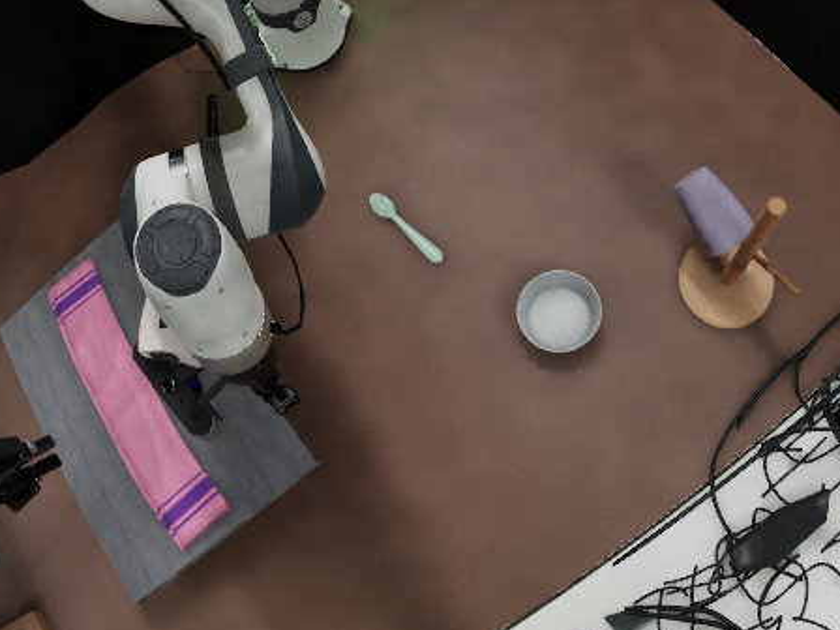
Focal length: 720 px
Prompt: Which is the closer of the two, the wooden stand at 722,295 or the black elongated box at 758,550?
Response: The black elongated box is nearer.

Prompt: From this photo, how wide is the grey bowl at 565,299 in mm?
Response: Maybe 119 mm.

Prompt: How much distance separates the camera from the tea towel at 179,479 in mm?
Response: Estimated at 890 mm.

